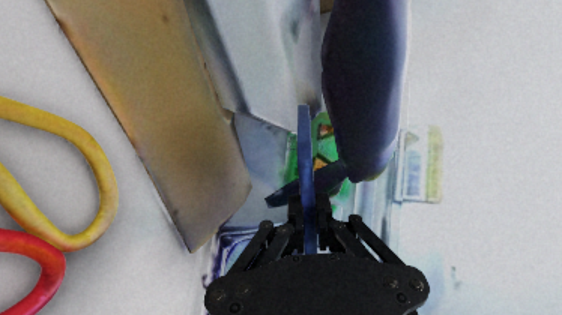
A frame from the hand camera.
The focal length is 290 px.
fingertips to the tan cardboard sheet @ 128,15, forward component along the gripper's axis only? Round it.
8 centimeters
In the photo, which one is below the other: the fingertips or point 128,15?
the fingertips
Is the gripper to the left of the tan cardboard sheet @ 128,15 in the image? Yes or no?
no
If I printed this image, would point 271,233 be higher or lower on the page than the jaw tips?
lower
